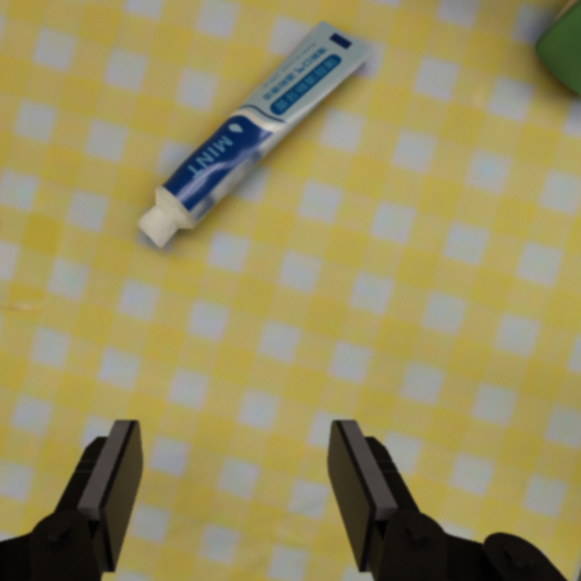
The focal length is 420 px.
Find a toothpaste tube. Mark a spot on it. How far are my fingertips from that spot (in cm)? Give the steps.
Where the fingertips would meet: pixel (235, 446), depth ≈ 13.5 cm
Toothpaste tube: pixel (267, 118), depth ≈ 28.0 cm
Forward = object depth − fingertip depth = 28.0 − 13.5 = 14.5 cm
Right of the fingertips ≈ 2.3 cm
Down from the fingertips ≈ -17.6 cm
Straight-line distance = √(forward² + right² + down²) = √(14.5² + 2.3² + (-17.6)²) = 22.9 cm
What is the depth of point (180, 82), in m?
0.31
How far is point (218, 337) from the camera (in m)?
0.31
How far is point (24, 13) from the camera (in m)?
0.31
